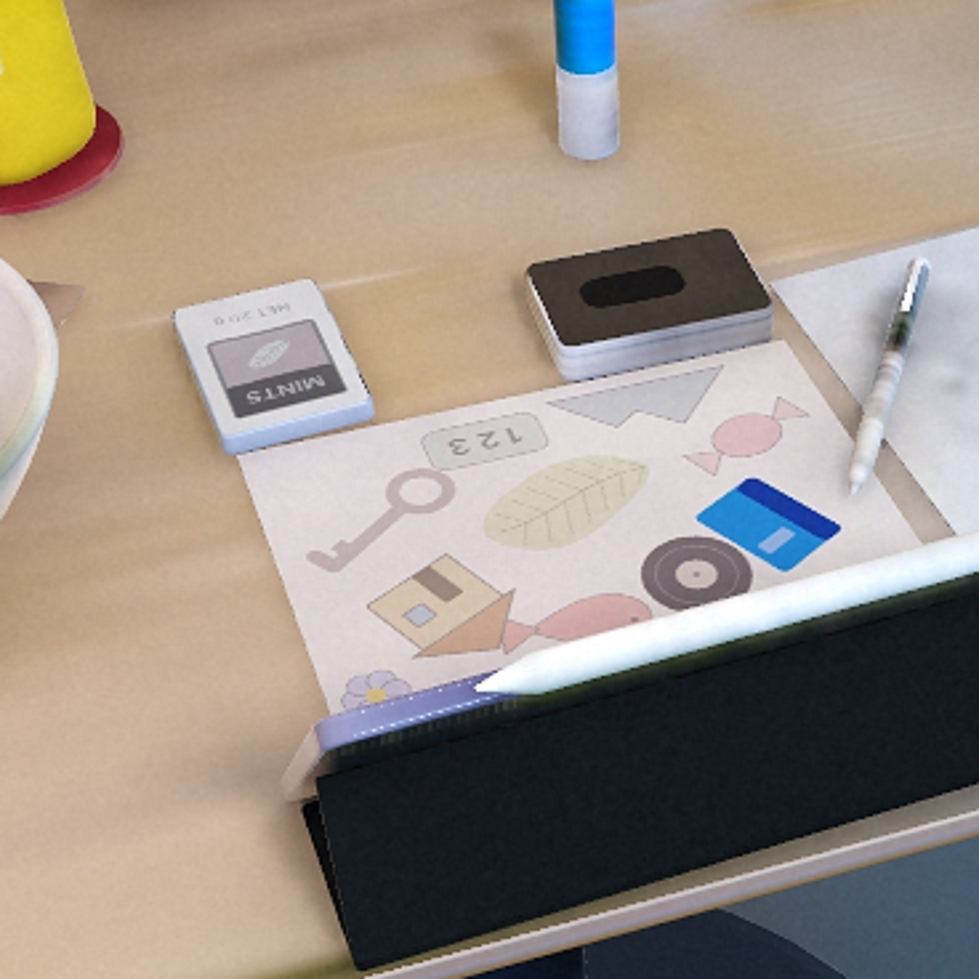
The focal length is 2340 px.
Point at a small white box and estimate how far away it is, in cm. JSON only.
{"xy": [280, 344], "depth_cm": 91.2}
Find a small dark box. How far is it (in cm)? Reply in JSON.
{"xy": [597, 331], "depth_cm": 90.5}
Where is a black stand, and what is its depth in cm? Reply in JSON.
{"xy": [775, 671], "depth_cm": 70.9}
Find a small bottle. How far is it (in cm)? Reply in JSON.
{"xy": [597, 107], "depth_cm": 100.6}
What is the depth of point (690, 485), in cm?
86.1
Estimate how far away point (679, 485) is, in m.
0.861
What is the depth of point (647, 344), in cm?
90.7
